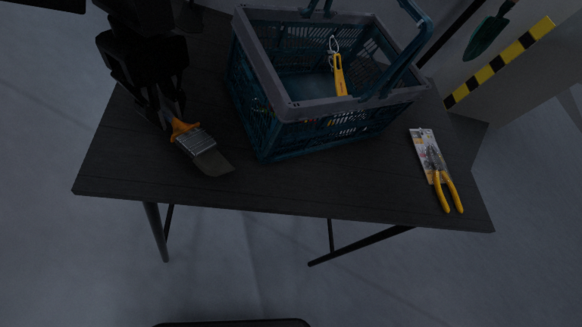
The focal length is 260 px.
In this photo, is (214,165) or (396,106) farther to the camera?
(396,106)

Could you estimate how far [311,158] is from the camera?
1.589ft

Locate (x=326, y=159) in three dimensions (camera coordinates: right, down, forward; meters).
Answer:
(0.067, -0.008, 0.496)

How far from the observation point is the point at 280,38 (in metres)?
0.467

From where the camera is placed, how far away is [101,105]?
50.87 inches

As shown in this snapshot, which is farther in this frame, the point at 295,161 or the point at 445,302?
the point at 445,302

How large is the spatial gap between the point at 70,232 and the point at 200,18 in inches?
38.53

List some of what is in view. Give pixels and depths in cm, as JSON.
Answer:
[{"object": "trowel", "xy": [482, 34], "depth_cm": 51.7}, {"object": "paint roller", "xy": [340, 85], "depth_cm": 51.5}, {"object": "blue crate", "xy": [278, 135], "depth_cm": 38.0}]

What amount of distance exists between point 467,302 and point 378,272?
585 millimetres

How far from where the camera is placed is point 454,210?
0.549 metres

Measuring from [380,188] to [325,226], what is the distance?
93.3 cm

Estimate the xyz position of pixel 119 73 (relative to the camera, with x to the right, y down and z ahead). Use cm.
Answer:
(-20.0, -10.5, 30.6)

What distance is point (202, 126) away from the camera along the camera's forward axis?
438mm

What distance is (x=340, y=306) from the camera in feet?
4.016

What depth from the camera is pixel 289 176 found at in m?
0.449

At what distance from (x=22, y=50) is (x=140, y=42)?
5.190ft

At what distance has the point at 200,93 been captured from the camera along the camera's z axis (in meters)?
0.469
